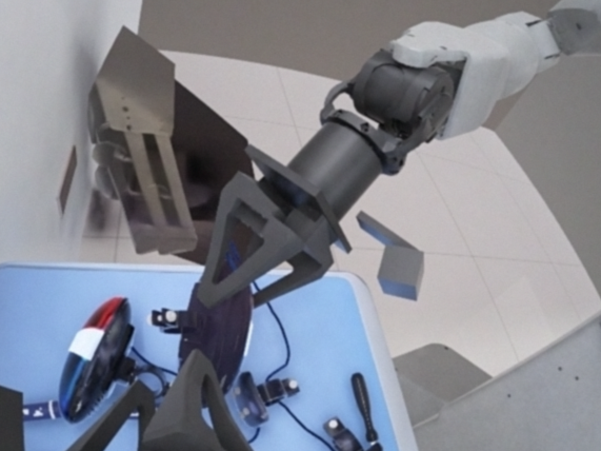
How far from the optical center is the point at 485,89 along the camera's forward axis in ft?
1.035

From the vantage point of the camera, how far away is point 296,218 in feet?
0.806

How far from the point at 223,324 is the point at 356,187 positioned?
0.425 feet

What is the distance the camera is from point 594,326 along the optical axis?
27.0 cm

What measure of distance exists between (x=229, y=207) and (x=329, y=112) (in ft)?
0.353

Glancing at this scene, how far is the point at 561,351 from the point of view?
29.9cm

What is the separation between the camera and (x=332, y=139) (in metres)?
0.262

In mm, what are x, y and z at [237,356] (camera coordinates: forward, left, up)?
(245, 43, -87)

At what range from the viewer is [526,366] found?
336mm

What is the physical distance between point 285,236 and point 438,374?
718 mm

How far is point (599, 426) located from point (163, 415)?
38.1cm

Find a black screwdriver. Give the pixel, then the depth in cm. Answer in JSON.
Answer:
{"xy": [362, 403], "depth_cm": 31.0}

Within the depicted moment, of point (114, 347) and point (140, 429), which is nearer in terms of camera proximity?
point (140, 429)

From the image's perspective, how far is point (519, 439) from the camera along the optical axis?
1.093 ft

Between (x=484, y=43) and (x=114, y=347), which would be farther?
(x=484, y=43)

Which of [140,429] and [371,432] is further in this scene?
[371,432]

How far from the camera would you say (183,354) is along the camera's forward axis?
0.241 meters

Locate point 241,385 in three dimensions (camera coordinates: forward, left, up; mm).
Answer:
(271, 46, -120)
